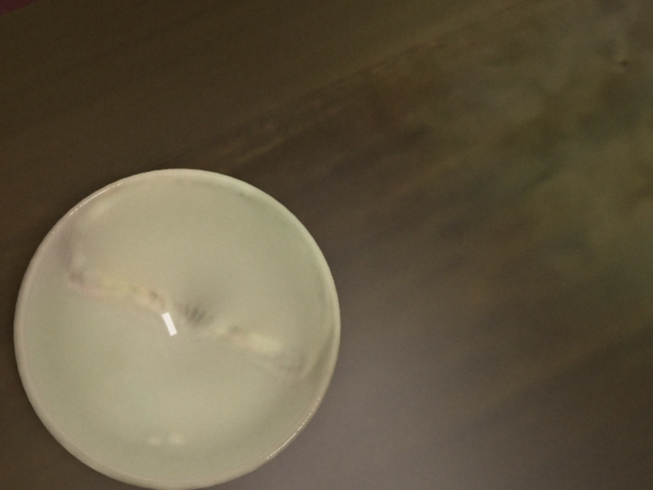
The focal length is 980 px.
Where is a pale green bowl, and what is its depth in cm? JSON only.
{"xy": [172, 348], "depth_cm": 36.8}
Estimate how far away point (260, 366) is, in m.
0.363
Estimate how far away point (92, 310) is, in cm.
35.7
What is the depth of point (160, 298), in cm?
36.9
